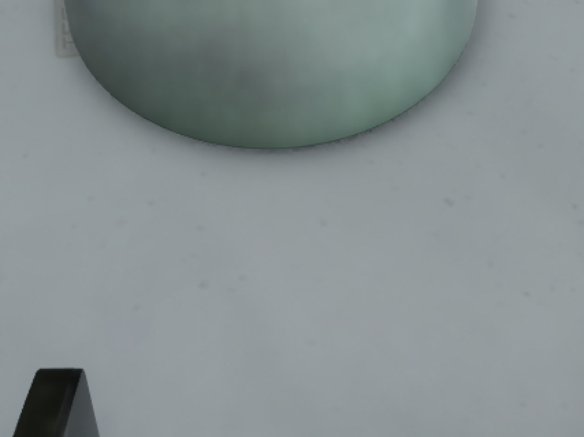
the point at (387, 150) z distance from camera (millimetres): 249
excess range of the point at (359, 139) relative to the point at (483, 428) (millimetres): 46
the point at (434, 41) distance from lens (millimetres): 241
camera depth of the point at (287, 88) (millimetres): 227
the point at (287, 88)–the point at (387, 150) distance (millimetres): 42
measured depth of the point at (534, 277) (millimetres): 227
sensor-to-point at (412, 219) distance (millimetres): 237
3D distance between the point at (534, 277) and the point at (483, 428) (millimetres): 48
